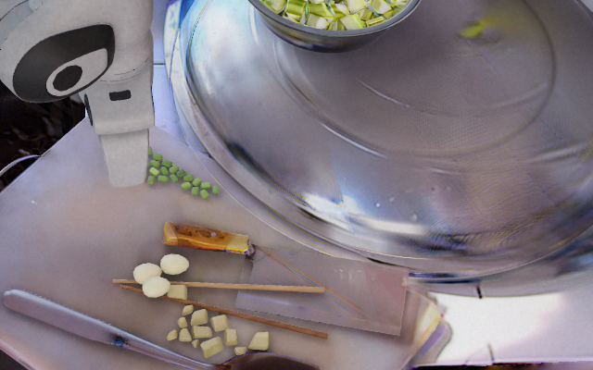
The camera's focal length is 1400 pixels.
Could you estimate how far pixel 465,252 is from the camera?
The z-distance from the camera to pixel 465,252 is 5.4 ft.

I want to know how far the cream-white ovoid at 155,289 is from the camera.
From where the picture was taken, the cream-white ovoid at 155,289 is about 5.1 ft away.

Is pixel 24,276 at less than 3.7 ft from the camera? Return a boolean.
False

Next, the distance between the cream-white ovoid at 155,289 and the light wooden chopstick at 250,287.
The light wooden chopstick at 250,287 lies at a distance from the cream-white ovoid at 155,289 of about 0.4 ft.

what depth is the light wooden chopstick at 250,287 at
In this image, the depth of the light wooden chopstick at 250,287 is roughly 5.2 ft.

